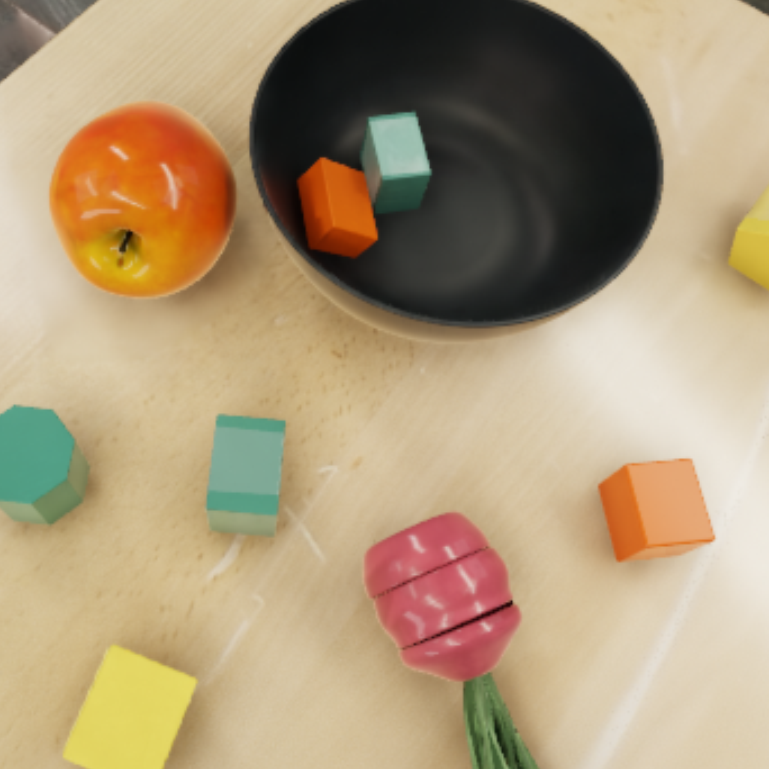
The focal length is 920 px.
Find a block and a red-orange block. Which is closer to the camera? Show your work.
Block: at (383, 160), depth ≈ 40.7 cm
Red-orange block: at (644, 500), depth ≈ 35.1 cm
Compare the depths: 35.1 < 40.7
Closer to the camera: red-orange block
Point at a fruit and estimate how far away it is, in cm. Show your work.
Pixel: (124, 228)
Edges: (100, 114), (187, 287)
Span in pixels = √((187 − 100)² + (287 − 114)²) = 194 px
True span ≈ 7.9 cm
Depth = focal length × true span ÷ span in pixels = 920 × 7.9 ÷ 194 = 37.5 cm
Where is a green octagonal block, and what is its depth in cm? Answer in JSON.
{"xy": [14, 462], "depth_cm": 34.3}
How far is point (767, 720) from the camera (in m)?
0.35
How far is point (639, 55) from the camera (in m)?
0.48
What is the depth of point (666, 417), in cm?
39.9
